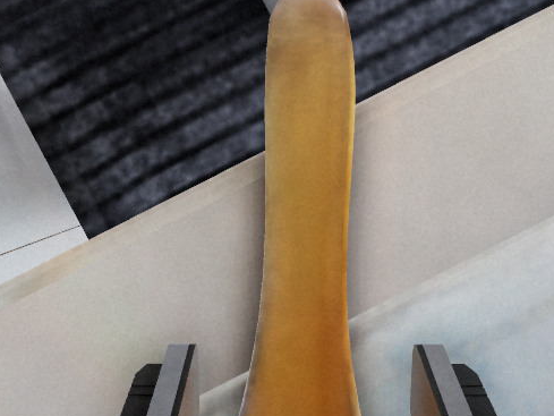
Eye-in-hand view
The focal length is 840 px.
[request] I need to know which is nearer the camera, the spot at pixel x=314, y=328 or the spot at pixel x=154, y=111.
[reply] The spot at pixel x=314, y=328.
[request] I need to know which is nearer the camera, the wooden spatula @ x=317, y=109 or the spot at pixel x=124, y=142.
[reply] The wooden spatula @ x=317, y=109.
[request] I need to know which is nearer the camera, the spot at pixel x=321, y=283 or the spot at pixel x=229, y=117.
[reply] The spot at pixel x=321, y=283.
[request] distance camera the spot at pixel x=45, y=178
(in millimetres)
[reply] 906 millimeters.
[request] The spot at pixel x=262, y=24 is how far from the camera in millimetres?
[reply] 1022 millimeters.
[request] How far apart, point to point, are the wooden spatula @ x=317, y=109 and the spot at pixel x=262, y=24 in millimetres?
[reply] 834 millimeters.
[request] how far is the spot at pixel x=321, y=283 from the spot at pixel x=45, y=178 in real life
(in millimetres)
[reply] 739 millimeters.
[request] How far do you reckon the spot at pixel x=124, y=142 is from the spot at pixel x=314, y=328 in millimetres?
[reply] 848 millimeters.
